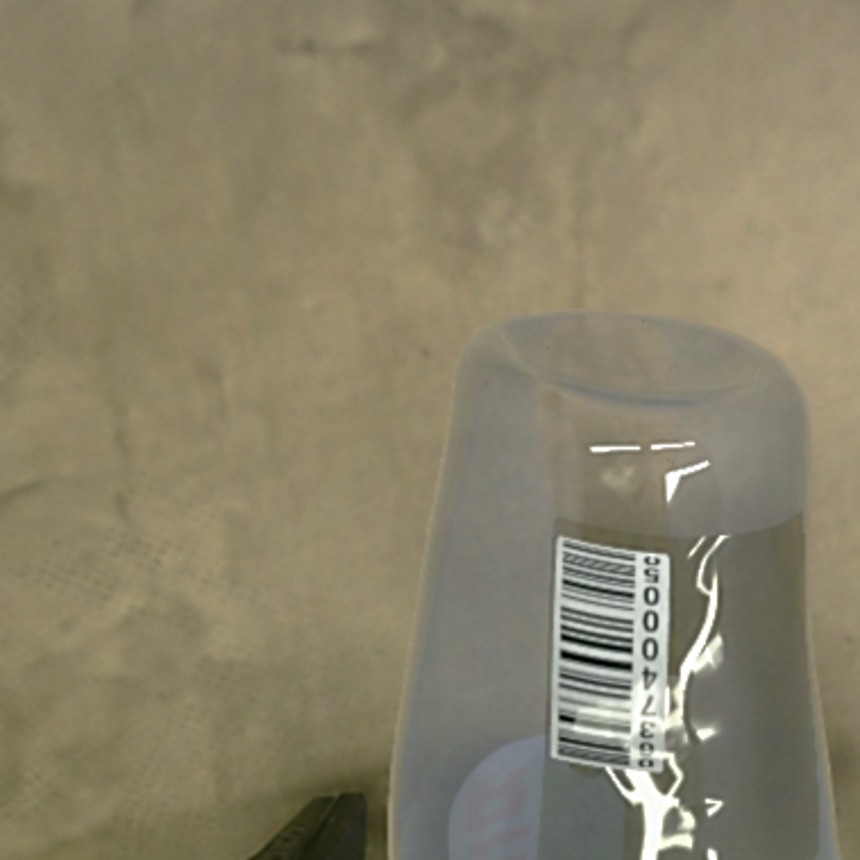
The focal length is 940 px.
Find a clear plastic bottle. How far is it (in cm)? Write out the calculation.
Pixel: (602, 768)
Opposite edges: (394, 738), (825, 738)
Size in the image = 825 - 394 = 431 px
Physical size ≈ 5.4 cm
Distance from the camera = focal length × physical size / size in the image = 940 × 5.4 / 431 = 11.8 cm
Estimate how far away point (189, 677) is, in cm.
15.8
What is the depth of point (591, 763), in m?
0.107
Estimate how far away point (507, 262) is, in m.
0.137
